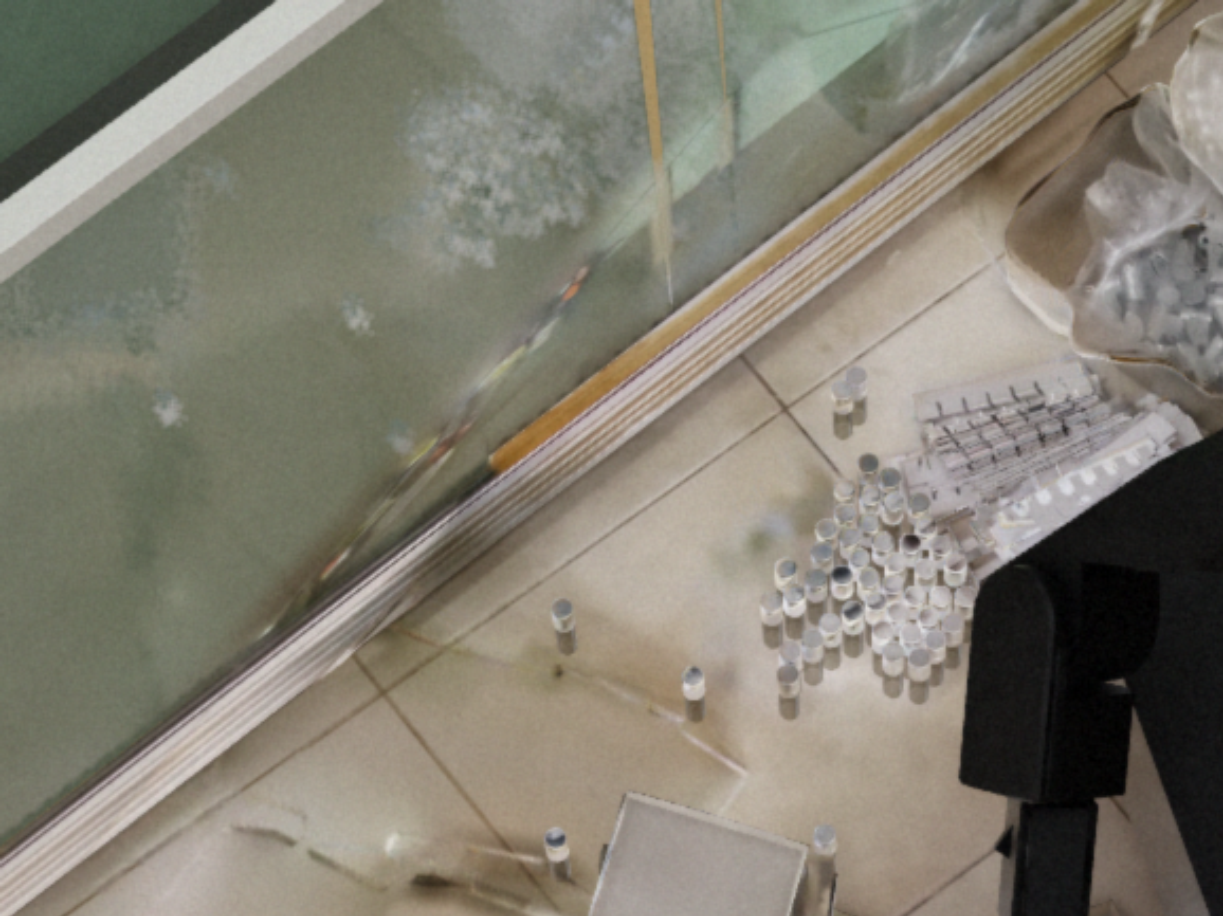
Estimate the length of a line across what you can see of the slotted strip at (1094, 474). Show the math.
True size ≈ 13.8 cm
Endpoints: (1032, 520), (1167, 422)
Size in the image = √((1167 - 1032)² + (520 - 422)²) = 167 px
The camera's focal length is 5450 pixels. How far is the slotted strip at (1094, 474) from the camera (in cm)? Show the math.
Depth = focal length × true size / size in the image = 5450 × 13.8 / 167 = 450.4 cm
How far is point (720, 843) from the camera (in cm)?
416.1
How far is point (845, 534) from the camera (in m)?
4.296
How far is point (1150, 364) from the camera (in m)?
4.406
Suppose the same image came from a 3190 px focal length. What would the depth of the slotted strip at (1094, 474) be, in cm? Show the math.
Depth = focal length × true size / size in the image = 3190 × 13.8 / 167 = 263.6 cm
